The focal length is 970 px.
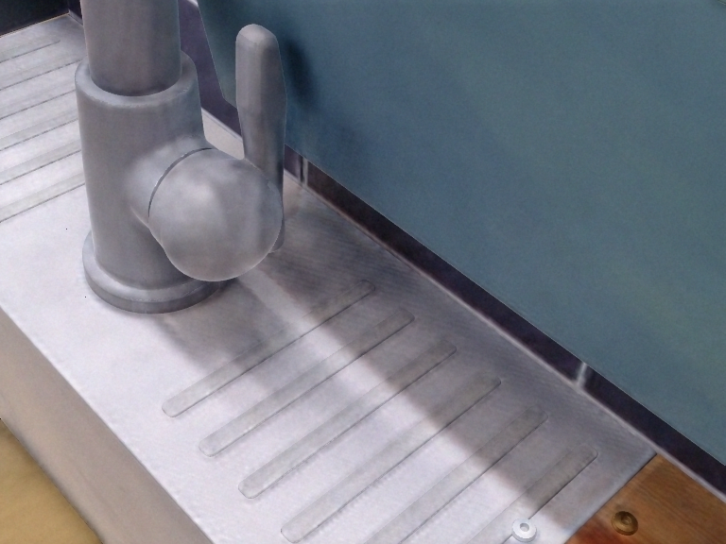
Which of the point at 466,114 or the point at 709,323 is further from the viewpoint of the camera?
the point at 466,114

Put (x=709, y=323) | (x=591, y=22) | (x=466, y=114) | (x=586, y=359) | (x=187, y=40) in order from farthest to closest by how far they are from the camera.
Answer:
(x=187, y=40)
(x=586, y=359)
(x=466, y=114)
(x=709, y=323)
(x=591, y=22)

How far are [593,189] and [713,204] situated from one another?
0.095 feet

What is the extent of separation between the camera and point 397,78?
0.23m

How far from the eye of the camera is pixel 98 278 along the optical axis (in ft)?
1.03

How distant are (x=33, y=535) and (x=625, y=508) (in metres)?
0.22

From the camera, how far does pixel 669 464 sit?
28.1 centimetres

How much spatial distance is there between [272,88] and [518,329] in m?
0.11

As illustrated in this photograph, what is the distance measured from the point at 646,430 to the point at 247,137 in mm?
143

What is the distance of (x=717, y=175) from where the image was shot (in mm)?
173

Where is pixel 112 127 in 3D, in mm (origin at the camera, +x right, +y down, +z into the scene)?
(-70, -40, 272)

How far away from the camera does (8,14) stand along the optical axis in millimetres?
422

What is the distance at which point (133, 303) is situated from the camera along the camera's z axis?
309 millimetres

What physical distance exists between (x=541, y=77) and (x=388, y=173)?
0.08m

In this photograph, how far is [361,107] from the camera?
253 mm

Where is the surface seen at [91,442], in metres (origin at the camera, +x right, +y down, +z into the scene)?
(-0.085, 0.053, 0.304)

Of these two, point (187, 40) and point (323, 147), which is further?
point (187, 40)

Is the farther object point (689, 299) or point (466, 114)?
point (466, 114)

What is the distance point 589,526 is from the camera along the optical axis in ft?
0.87

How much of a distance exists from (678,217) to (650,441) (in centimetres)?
11.6

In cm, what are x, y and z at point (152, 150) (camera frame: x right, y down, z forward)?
(-6.0, -3.5, 27.8)

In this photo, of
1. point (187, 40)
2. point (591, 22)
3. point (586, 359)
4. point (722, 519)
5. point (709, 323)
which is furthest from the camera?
point (187, 40)

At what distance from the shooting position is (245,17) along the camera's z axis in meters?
0.27
